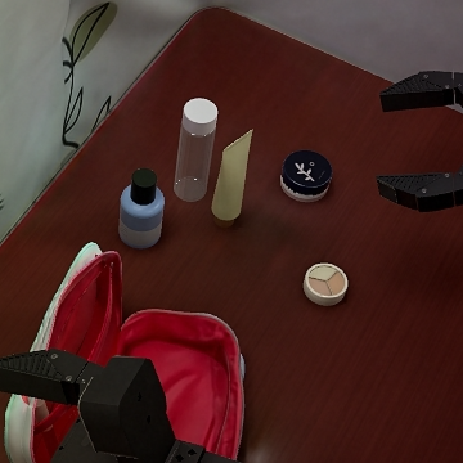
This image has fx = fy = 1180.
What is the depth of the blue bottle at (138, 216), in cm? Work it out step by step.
Physical size ≈ 4.4 cm
Edge pixels: (119, 215), (161, 219)
Apparent size = sqrt((161 - 119)^2 + (219 - 215)^2) = 42 px
Distance = focal length * physical size / apparent size = 1180 * 4.4 / 42 = 123.6 cm
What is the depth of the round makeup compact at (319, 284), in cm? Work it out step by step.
Physical size ≈ 4.6 cm
Edge pixels: (303, 284), (347, 284)
Apparent size = 347 - 303 = 44 px
Distance = focal length * physical size / apparent size = 1180 * 4.6 / 44 = 123.4 cm
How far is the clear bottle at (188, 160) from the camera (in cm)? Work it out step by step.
Physical size ≈ 3.7 cm
Edge pixels: (176, 159), (210, 164)
Apparent size = sqrt((210 - 176)^2 + (164 - 159)^2) = 34 px
Distance = focal length * physical size / apparent size = 1180 * 3.7 / 34 = 128.4 cm
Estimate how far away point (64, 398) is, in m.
0.851
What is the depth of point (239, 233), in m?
1.281
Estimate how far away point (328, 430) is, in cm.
114.4
